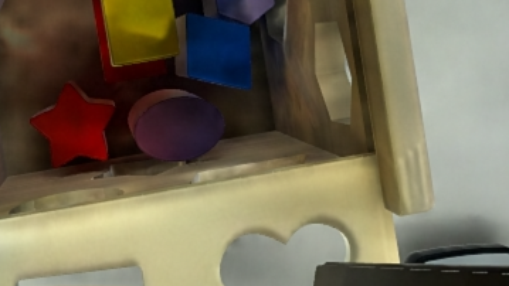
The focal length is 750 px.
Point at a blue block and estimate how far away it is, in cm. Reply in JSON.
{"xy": [223, 64], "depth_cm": 28.8}
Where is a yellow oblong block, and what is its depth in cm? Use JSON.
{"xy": [139, 13], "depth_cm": 25.3}
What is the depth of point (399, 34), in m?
0.20
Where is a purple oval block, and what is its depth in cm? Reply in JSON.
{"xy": [182, 116], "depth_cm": 27.5}
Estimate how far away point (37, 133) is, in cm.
32.4
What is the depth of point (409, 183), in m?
0.20
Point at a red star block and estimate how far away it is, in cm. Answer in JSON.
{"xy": [73, 138], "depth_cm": 29.0}
